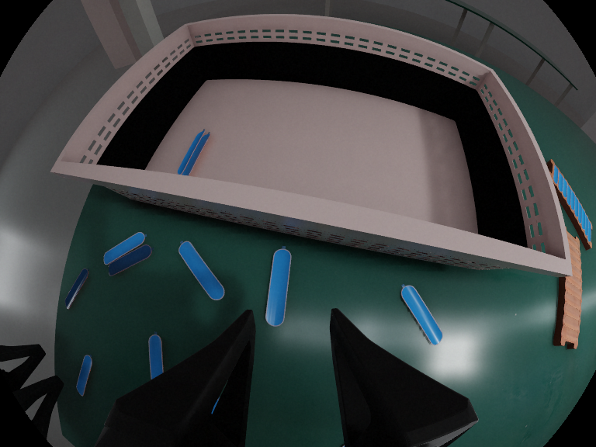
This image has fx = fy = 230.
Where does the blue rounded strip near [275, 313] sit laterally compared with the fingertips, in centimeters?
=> Left 1.4 centimeters
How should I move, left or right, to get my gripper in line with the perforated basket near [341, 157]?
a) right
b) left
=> a) right
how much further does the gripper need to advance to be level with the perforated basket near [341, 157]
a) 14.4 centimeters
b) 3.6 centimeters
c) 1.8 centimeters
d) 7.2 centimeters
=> a) 14.4 centimeters
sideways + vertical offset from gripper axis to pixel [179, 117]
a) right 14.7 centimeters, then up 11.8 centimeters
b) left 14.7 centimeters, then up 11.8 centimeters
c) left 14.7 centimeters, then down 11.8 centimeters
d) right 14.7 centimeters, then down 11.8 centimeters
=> b) left 14.7 centimeters, then up 11.8 centimeters
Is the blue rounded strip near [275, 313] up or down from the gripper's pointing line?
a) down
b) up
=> a) down
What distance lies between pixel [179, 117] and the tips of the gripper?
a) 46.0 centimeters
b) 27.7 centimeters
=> b) 27.7 centimeters
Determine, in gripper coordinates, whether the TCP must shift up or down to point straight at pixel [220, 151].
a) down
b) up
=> b) up
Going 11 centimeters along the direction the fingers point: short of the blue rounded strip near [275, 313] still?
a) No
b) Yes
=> a) No
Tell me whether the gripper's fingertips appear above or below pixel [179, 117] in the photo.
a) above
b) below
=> b) below
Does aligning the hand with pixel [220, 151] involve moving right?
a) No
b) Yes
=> a) No
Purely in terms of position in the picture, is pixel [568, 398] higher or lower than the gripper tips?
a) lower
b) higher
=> a) lower
